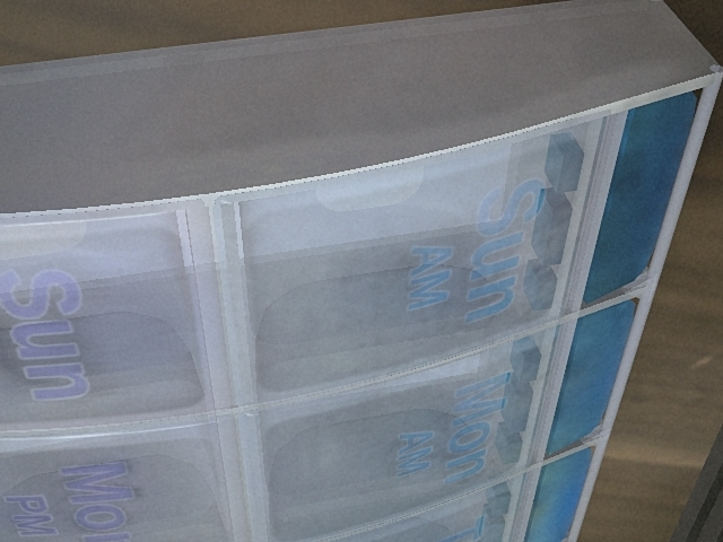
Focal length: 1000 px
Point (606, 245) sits one hundred eighteen millimetres from the camera.
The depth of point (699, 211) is one hundred forty-seven millimetres.
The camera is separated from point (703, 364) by one hundred seventy-five millimetres.
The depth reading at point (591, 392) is one hundred forty-one millimetres.
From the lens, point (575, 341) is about one hundred thirty millimetres away.
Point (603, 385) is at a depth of one hundred forty-one millimetres.
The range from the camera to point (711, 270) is one hundred fifty-seven millimetres.
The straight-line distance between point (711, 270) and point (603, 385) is thirty-one millimetres.
